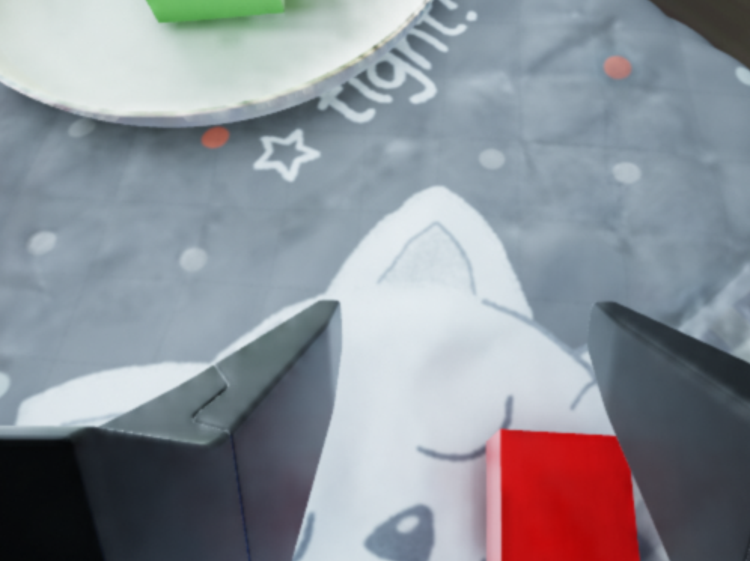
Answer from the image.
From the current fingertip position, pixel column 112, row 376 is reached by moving 9.9 centimetres left, 3.9 centimetres down and 3.9 centimetres forward.
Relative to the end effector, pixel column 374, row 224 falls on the left.
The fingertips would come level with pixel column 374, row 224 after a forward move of 7.5 centimetres.
